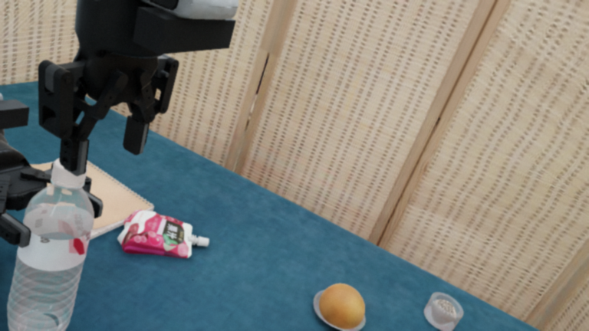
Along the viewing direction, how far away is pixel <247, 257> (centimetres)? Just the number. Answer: 76.8
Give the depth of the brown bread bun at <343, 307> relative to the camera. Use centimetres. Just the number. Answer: 67.2
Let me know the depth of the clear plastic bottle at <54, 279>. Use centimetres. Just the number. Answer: 47.1
